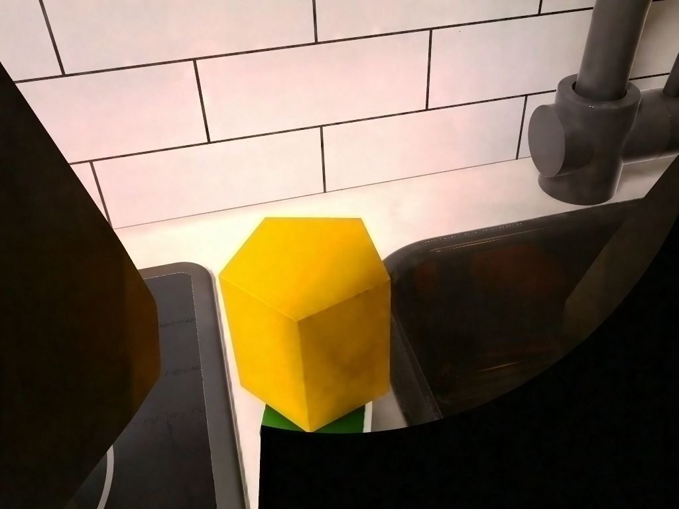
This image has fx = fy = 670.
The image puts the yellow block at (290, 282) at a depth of fifteen centimetres.
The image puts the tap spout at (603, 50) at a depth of twenty-six centimetres.
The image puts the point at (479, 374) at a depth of thirty centimetres.
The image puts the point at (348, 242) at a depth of sixteen centimetres.
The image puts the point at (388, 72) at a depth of twenty-nine centimetres.
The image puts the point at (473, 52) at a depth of twenty-nine centimetres.
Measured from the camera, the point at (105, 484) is twenty centimetres away.
